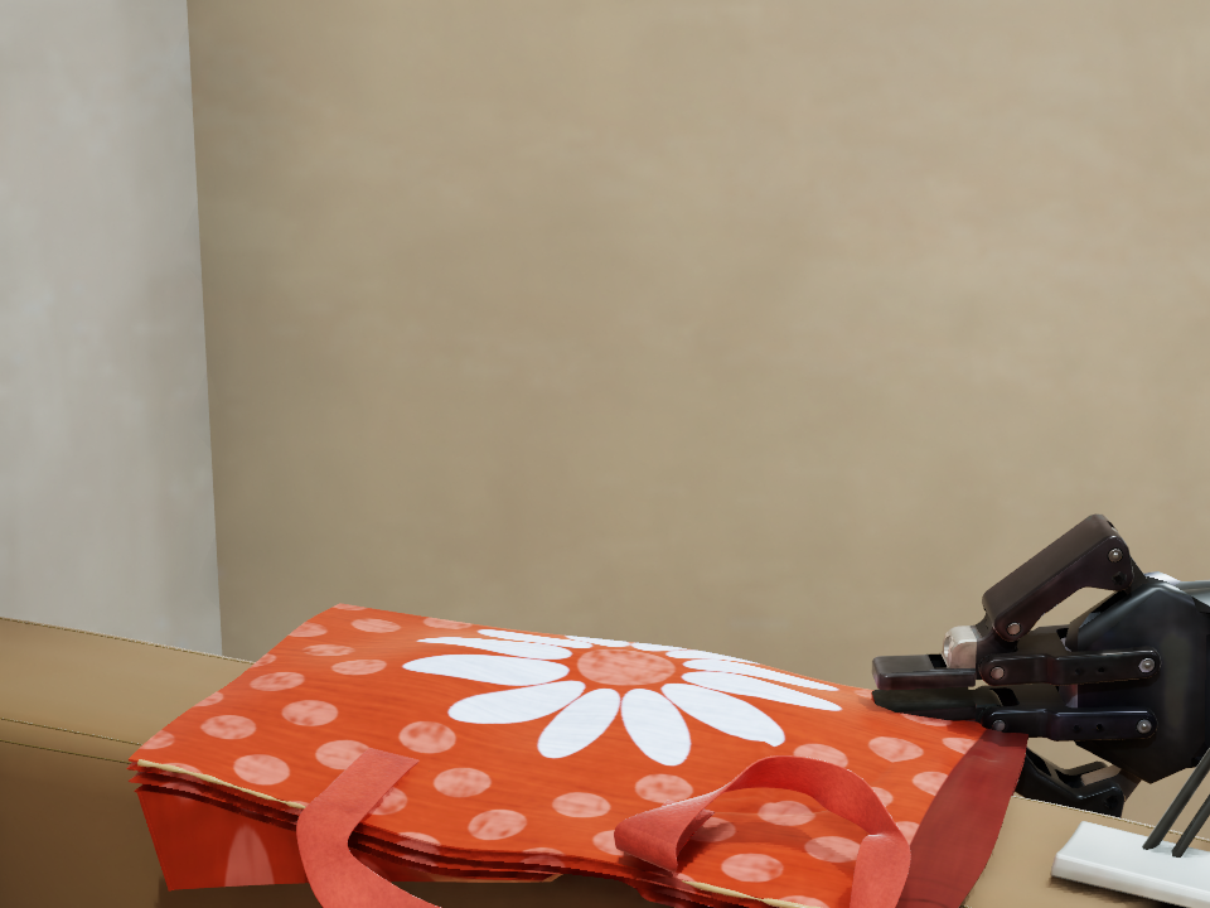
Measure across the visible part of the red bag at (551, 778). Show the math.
True size ≈ 30.0 cm
Endpoints: (152, 736), (1001, 827)
Apparent size = √((1001 - 152)² + (827 - 736)²) = 854 px
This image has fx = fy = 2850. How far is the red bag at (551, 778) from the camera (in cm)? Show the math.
Depth = focal length × true size / apparent size = 2850 × 30.0 / 854 = 100.1 cm
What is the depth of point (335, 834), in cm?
95.9
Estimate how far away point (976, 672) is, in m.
1.09
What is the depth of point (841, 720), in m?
1.06
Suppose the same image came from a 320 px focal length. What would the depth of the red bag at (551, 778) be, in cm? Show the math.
Depth = focal length × true size / apparent size = 320 × 30.0 / 854 = 11.2 cm
